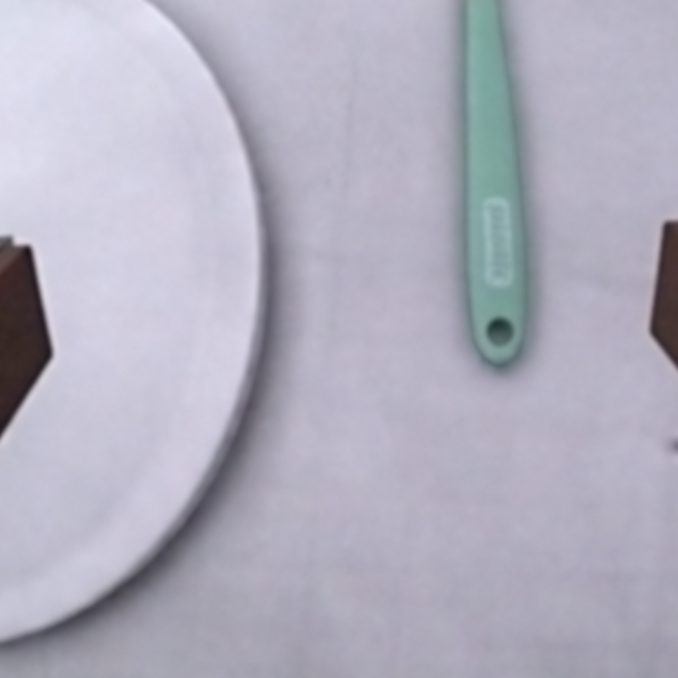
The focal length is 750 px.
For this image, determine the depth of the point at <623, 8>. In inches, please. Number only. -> 7.7
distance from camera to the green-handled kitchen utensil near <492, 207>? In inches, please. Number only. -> 7.2
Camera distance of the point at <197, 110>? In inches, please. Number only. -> 7.3
